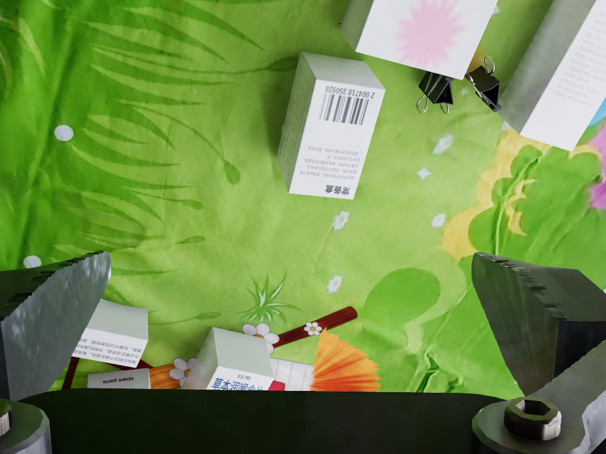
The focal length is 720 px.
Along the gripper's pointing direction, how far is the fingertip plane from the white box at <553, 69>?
The approach-axis offset between the TCP and the white box at <553, 69> is 22.4 cm.
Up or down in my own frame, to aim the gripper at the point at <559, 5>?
To aim directly at the point at <559, 5>, the end effector must shift, in its own frame, up.
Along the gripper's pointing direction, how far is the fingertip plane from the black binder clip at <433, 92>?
The approach-axis offset between the TCP and the black binder clip at <433, 92> is 22.9 cm.
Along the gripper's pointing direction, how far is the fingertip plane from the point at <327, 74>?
The approach-axis offset between the TCP and the point at <327, 74> is 19.8 cm.
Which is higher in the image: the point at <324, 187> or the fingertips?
The point at <324, 187> is higher in the image.
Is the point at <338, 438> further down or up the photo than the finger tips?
The point at <338, 438> is further down in the photo.
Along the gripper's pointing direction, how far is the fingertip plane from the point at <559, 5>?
The approach-axis offset between the TCP and the point at <559, 5> is 24.0 cm.
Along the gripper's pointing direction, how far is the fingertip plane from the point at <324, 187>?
The approach-axis offset between the TCP and the point at <324, 187> is 20.8 cm.
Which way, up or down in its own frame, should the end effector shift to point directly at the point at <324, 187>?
In the end effector's frame, the vertical direction toward the point at <324, 187> is down.
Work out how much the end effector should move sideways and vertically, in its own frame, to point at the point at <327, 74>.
To center the point at <327, 74> on the tool axis, the gripper moves 1.3 cm to the right and 3.3 cm up.
